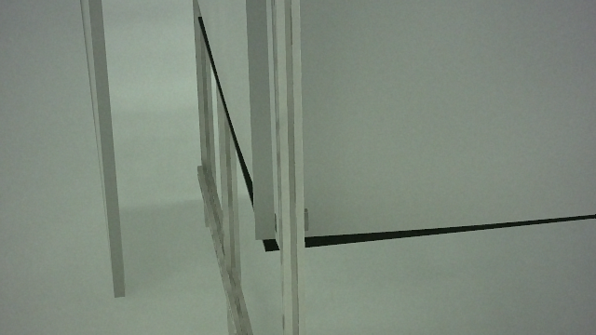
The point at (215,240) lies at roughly 3.2 meters from the camera.
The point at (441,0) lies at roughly 2.0 meters from the camera.
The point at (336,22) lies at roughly 2.0 meters from the camera.
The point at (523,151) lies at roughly 2.1 meters from the camera.
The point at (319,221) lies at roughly 2.2 meters from the camera.
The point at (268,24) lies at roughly 2.0 meters from the camera.
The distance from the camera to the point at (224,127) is 2.9 meters.
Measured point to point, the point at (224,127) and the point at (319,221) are 0.8 meters apart.
